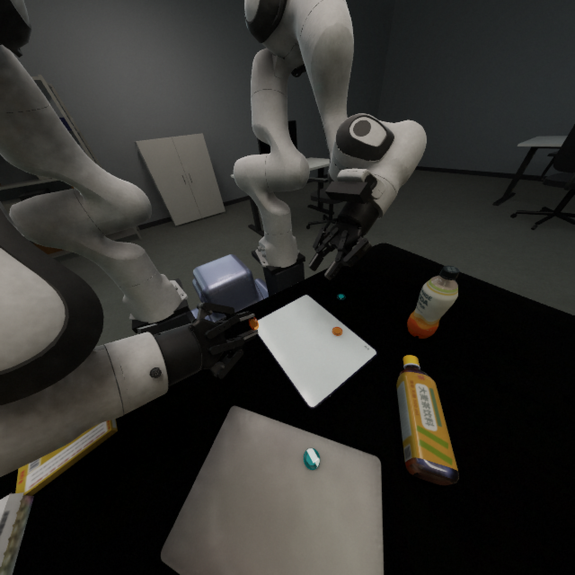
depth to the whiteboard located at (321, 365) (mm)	488
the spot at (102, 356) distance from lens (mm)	216
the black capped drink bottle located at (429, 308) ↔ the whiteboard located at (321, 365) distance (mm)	284
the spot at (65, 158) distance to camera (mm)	371
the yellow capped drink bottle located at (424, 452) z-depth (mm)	305
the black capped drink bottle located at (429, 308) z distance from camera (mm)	450
